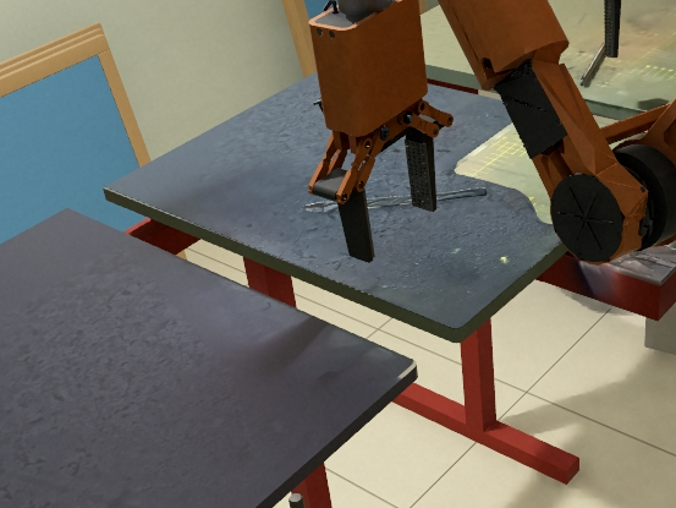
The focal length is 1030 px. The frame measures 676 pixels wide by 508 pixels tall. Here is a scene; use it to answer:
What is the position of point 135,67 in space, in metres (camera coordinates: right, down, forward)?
(-0.506, -0.464, 2.572)

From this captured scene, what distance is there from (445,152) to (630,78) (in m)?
0.276

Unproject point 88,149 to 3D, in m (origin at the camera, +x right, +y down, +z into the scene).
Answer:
(-0.565, -0.236, 2.338)

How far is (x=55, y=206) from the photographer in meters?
2.296

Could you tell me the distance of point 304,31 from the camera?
2.755 m

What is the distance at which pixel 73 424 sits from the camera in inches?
32.90

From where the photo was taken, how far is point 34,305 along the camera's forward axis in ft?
3.256

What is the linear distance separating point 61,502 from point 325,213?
1.395ft

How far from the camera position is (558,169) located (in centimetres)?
62.3

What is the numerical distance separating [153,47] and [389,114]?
1.962 metres

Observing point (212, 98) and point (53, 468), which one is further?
point (212, 98)

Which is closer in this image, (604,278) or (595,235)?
(595,235)

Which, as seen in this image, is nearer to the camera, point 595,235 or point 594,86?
point 595,235

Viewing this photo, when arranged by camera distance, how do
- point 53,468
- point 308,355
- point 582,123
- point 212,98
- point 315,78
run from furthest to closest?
point 212,98
point 315,78
point 308,355
point 53,468
point 582,123

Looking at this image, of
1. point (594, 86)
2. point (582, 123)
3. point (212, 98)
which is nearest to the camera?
point (582, 123)

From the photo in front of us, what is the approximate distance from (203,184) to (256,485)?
48.4 cm

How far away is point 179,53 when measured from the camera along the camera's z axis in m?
2.663

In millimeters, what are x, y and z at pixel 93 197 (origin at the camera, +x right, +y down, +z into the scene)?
(-559, -129, 2361)

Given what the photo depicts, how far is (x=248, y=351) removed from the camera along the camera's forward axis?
2.913ft

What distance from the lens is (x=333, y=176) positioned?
2.482ft

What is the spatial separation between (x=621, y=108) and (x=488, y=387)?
2.775ft

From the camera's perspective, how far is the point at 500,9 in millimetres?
609

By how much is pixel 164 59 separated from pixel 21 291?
1.708 meters
